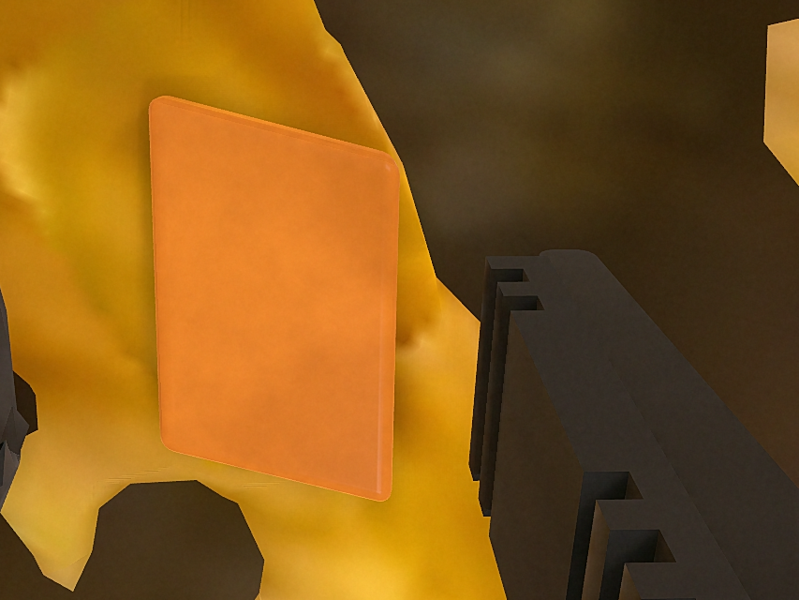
To grasp the carrot slice at pixel (249, 338), what opening width is needed (m)? Leave out the unit. Answer: 0.019
What's the depth to the carrot slice at pixel (249, 338) (m)? Leave out the unit. Answer: 0.081
Tell me how long the carrot slice at pixel (249, 338) is, end to end. I need it in m. Leave out the unit. Answer: 0.028
